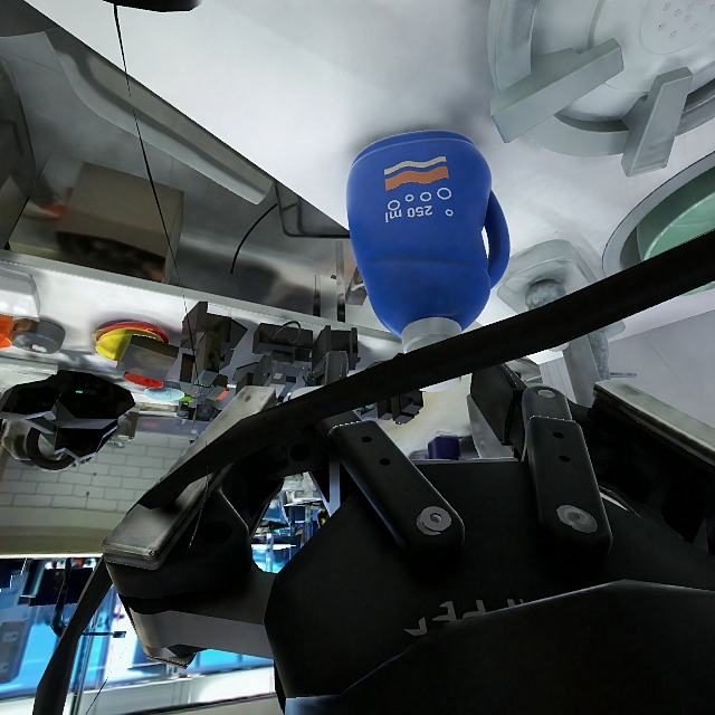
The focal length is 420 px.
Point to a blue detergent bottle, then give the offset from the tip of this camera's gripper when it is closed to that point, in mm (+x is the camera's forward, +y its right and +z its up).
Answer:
[426, 244], offset (-2, 8, 50)

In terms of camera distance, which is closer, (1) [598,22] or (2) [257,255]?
(1) [598,22]

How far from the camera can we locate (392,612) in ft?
0.209

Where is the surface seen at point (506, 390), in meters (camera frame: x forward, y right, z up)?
(0.137, 0.049, -0.011)

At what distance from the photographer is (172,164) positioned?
121.2 centimetres

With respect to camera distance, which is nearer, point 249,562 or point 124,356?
point 249,562

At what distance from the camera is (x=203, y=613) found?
7.0 centimetres

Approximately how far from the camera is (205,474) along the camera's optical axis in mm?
70

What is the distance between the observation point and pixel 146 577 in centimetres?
7.0

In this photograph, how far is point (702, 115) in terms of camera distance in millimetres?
189

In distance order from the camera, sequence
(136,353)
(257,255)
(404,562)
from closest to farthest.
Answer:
(404,562) → (136,353) → (257,255)

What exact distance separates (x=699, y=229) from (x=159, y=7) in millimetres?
418

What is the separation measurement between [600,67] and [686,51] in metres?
0.036

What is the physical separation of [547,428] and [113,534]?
0.093 m

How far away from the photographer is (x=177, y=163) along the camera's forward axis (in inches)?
47.59

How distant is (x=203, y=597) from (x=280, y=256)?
62.70 inches

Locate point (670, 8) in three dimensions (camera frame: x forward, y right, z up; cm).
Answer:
(14.7, 11.1, 12.3)

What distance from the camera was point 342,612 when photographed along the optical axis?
0.064m
